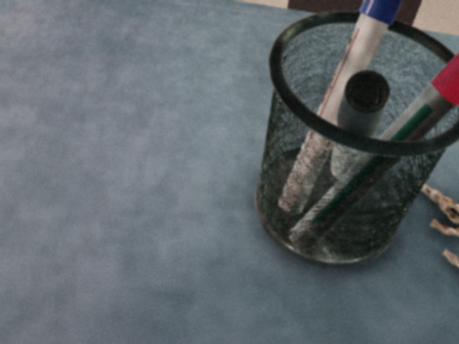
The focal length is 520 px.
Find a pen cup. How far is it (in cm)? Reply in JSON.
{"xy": [383, 209], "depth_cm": 22.5}
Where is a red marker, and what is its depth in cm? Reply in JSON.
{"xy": [407, 130], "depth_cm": 21.9}
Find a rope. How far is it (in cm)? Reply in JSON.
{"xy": [450, 203], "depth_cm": 29.8}
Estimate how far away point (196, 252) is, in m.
0.256
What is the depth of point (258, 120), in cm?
32.3
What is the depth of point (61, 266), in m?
0.241
